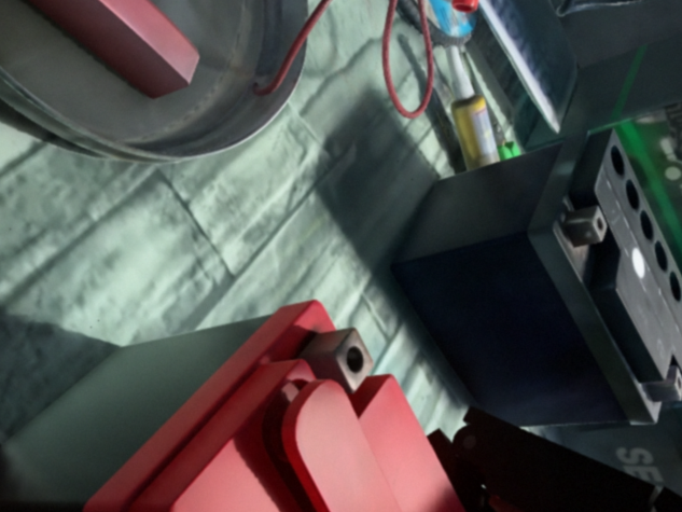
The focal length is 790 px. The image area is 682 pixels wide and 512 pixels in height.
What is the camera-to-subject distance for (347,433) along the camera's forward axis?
16.0 cm

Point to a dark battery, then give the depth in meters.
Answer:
(589,342), 0.330 meters

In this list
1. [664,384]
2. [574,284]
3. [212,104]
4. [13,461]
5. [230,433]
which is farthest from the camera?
[664,384]

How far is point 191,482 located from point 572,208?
8.78 inches

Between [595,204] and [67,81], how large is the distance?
20.0 cm

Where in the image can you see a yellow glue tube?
(471,128)

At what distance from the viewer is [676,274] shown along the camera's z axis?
0.370 meters

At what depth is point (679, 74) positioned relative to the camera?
451 mm

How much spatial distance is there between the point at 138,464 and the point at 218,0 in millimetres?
196

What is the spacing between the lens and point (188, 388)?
0.580ft

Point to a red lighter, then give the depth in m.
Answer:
(110, 30), 0.234 m

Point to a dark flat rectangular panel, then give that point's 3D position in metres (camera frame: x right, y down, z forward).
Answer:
(533, 50), at (0.111, -0.119, 0.454)

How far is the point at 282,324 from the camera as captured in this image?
18.2 centimetres

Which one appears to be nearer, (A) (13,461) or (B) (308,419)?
(B) (308,419)

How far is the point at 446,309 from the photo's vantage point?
0.348 m

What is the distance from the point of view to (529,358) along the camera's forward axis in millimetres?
349

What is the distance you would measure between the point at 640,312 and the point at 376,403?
0.608 ft

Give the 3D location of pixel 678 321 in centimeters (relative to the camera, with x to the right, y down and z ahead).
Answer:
(15.4, 3.0, 35.9)

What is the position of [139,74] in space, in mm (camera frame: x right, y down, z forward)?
(-63, -57, 249)

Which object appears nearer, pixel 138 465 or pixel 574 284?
pixel 138 465

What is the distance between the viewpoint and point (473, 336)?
353 mm
